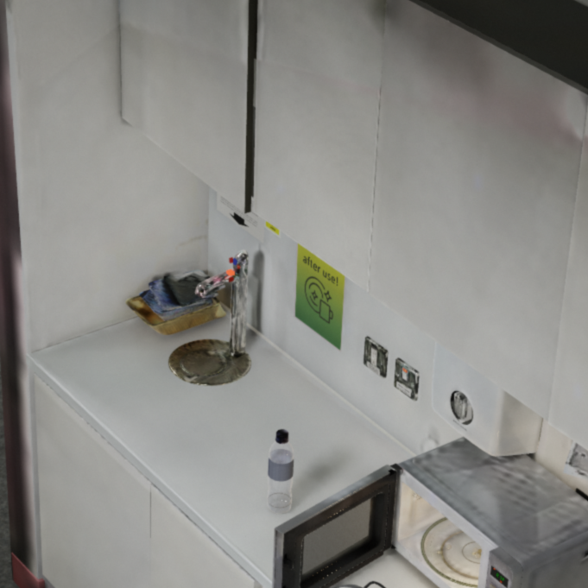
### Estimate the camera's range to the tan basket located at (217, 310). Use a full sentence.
The range from the camera to the tan basket located at (217, 310) is 17.0 ft.

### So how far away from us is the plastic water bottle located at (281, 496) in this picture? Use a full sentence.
In camera coordinates, the plastic water bottle located at (281, 496) has a depth of 14.7 ft.

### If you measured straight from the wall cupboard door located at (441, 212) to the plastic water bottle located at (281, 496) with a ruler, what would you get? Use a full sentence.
The 3D distance between the wall cupboard door located at (441, 212) and the plastic water bottle located at (281, 496) comes to 3.2 ft.

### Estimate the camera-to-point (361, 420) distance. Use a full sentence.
Looking through the camera, point (361, 420) is about 15.9 ft away.

